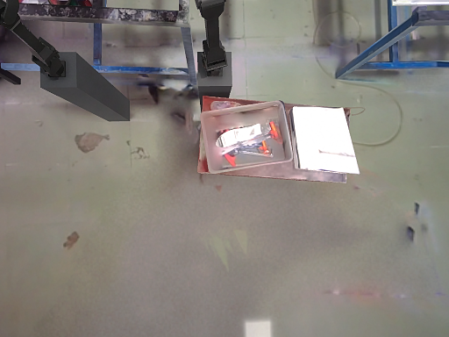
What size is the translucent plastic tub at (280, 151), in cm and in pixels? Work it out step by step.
Real size ≈ 37.5 cm
Edge pixels: (204, 143), (288, 129)
Apparent size = √((288 - 204)² + (143 - 129)²) = 85 px
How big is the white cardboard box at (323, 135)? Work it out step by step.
Real size ≈ 28.5 cm
Edge pixels: (320, 107), (327, 171)
Apparent size = √((327 - 320)² + (171 - 107)²) = 64 px
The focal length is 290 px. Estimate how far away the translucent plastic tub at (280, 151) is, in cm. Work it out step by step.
Distance from the camera = focal length × real size / apparent size = 290 × 37.5 / 85 = 127.9 cm
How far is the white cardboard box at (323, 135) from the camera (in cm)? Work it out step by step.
Distance from the camera = focal length × real size / apparent size = 290 × 28.5 / 64 = 129.1 cm
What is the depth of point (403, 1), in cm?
122.5
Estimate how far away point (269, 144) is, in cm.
134.1
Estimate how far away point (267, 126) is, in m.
1.342
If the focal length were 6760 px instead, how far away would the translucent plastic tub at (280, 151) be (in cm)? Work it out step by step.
Distance from the camera = focal length × real size / apparent size = 6760 × 37.5 / 85 = 2982.4 cm
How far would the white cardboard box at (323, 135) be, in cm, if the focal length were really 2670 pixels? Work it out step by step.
Distance from the camera = focal length × real size / apparent size = 2670 × 28.5 / 64 = 1189.0 cm
